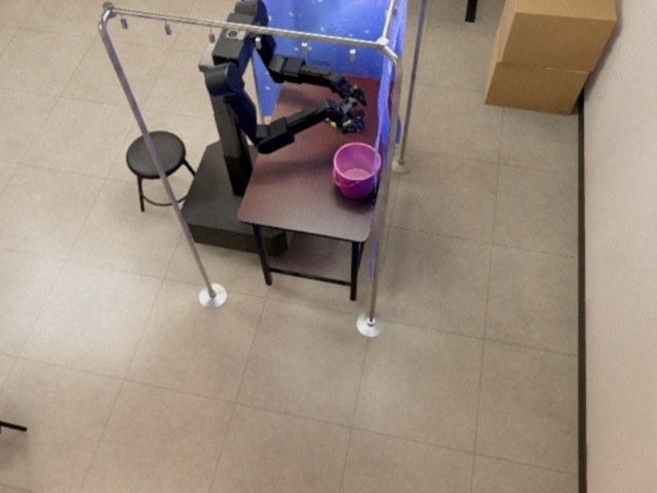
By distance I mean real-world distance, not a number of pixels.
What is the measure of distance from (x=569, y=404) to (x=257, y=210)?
182.3cm

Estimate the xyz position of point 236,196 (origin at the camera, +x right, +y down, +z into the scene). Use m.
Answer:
(-0.517, -0.280, 3.346)

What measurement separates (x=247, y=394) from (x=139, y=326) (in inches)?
28.59

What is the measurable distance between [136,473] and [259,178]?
1.528 metres

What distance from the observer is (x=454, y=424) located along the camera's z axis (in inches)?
115.57

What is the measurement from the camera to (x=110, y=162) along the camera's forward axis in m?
3.808

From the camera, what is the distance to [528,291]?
3.300 m

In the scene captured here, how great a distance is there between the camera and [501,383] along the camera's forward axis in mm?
3037

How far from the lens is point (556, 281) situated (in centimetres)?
332.6

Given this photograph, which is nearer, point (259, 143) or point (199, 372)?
point (259, 143)

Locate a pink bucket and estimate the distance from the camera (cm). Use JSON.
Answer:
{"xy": [355, 173], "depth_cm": 278.2}

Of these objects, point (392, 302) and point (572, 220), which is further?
point (572, 220)

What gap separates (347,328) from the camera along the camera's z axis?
3.204 m

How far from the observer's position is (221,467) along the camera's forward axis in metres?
2.849

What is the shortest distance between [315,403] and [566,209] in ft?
6.211

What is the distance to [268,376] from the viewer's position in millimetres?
3075

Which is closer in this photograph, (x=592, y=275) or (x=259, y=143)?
(x=259, y=143)

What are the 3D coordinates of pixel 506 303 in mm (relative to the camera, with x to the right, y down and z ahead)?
(977, 313, 3264)
